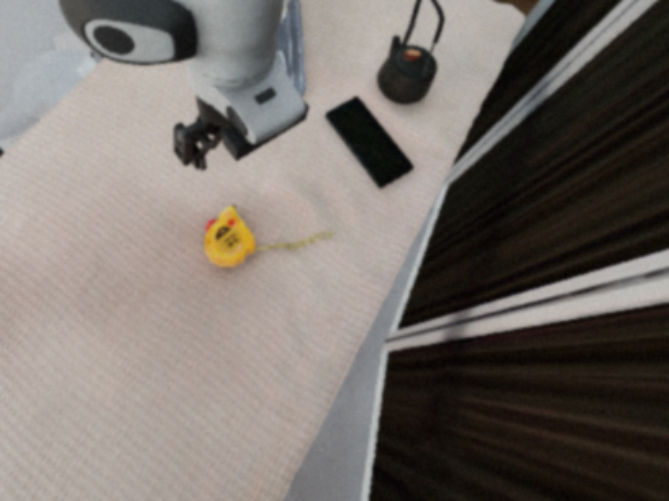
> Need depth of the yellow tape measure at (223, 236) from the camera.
61.6 centimetres
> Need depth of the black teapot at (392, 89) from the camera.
73.3 centimetres
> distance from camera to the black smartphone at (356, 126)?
72.7 centimetres
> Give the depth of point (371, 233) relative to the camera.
69.5 centimetres
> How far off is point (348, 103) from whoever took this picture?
73.6 centimetres
